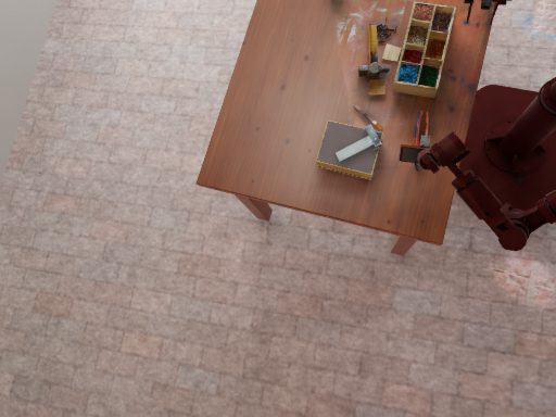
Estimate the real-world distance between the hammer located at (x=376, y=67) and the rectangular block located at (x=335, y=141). About 0.31 m
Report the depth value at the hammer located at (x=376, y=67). About 1.55 m
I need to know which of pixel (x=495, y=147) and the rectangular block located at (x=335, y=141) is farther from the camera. Pixel (x=495, y=147)
